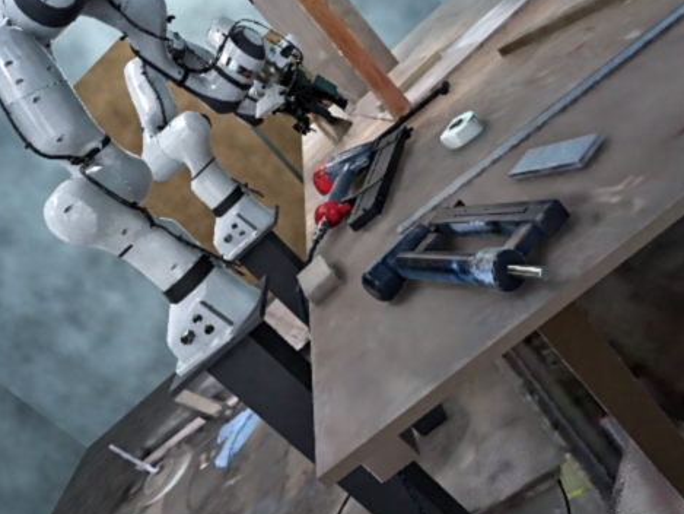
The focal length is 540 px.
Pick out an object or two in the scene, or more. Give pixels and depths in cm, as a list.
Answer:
- metal ruler (522, 132): 74.8 cm
- grey block (321, 276): 82.2 cm
- thin wooden strip (587, 8): 92.1 cm

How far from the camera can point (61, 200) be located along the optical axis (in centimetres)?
85.4

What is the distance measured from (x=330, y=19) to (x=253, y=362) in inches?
32.01

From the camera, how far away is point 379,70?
1322mm

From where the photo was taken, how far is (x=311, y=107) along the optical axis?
1336 millimetres

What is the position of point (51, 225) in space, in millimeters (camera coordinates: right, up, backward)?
(-469, 51, -869)

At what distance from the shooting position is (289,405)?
3.551 ft

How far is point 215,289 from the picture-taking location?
996mm

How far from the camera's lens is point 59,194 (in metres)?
0.857

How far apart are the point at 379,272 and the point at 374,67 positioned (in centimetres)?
83.8

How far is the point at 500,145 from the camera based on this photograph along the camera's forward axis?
30.29 inches

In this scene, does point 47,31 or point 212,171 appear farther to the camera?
point 212,171

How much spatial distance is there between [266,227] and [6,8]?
0.841m

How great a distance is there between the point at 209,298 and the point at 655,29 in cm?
79.5

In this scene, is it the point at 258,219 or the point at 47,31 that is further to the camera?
the point at 258,219

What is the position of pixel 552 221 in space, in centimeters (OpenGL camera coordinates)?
(19.7, 3.3, -50.7)

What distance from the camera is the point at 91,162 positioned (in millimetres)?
934

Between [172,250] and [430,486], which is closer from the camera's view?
[172,250]
